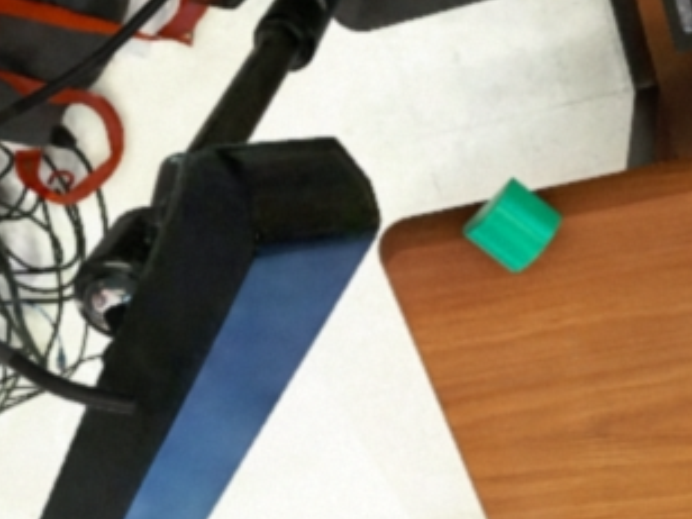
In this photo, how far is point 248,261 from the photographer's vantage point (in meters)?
0.236

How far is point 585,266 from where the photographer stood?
21.22 inches

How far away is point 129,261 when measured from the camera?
12.40 inches

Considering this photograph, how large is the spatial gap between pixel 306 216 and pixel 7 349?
3.60 inches

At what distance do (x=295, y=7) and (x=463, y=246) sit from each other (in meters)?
0.150

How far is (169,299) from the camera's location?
263mm

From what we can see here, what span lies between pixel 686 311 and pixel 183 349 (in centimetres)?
33.7

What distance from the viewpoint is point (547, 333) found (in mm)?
564

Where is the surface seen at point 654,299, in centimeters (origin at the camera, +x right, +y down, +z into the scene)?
(14.3, 1.9, 53.9)

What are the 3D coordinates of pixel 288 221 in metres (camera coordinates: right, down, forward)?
(-0.011, -0.008, 0.237)

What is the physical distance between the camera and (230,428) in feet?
0.952

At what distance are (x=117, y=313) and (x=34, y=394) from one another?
147.8 cm

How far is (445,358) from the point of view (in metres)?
0.586

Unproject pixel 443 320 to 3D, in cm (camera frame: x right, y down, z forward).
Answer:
(4.8, 3.0, 57.4)

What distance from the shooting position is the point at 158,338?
27.0 centimetres

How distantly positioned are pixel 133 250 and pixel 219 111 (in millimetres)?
89

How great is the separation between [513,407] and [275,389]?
12.80 inches

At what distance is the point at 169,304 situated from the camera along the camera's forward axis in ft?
0.865
